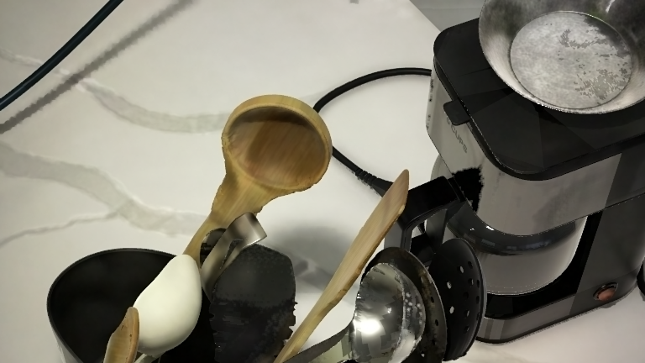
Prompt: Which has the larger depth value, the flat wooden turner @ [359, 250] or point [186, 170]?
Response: point [186, 170]

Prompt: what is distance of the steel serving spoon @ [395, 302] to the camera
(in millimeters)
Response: 946 mm

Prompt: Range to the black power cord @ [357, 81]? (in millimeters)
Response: 1354 mm

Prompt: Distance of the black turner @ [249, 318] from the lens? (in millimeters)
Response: 1035 mm

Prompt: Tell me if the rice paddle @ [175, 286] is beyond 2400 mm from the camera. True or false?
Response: false

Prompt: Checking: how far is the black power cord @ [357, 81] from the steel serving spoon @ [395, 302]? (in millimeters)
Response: 441 mm

